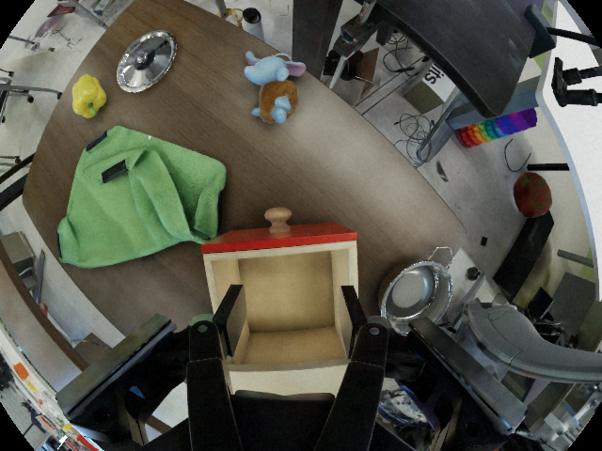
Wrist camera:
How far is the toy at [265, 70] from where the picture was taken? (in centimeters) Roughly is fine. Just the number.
20
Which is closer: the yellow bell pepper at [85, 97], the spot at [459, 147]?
yellow bell pepper at [85, 97]
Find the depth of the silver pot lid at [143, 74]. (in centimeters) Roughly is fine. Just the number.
22
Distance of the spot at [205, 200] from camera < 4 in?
No
